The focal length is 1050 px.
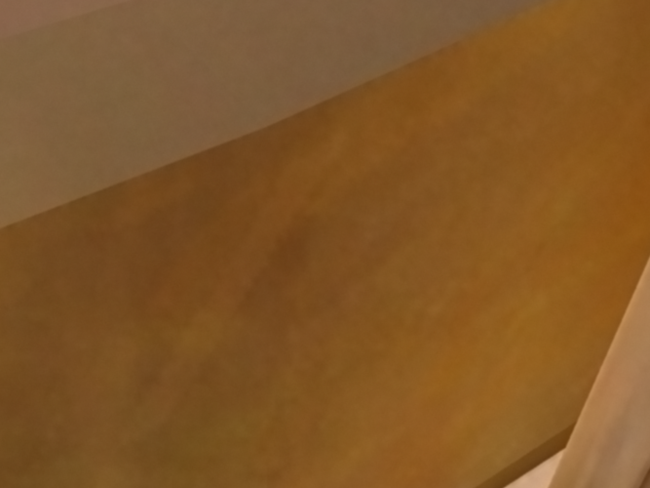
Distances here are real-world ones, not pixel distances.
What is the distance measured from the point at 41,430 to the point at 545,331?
0.102 m

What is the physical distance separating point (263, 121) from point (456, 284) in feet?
0.193

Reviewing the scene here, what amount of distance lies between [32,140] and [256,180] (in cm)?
2.4

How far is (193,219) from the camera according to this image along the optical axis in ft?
0.357

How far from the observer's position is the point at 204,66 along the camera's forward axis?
112mm

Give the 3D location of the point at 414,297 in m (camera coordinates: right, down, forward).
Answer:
(0.013, 0.008, 0.151)

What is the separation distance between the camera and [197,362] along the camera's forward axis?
128mm

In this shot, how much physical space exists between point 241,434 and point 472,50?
0.063 meters

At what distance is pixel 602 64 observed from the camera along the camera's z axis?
139 millimetres

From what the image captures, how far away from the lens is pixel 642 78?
0.486 feet

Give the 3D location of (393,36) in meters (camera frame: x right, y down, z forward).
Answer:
(0.008, -0.023, 0.116)

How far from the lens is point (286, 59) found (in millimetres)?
113

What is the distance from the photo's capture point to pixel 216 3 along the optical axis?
11.9 cm

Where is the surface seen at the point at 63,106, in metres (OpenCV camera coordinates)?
(-0.027, -0.014, 0.105)

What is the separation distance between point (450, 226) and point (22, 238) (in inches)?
2.59

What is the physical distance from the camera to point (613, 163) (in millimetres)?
161

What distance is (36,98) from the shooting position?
106 mm
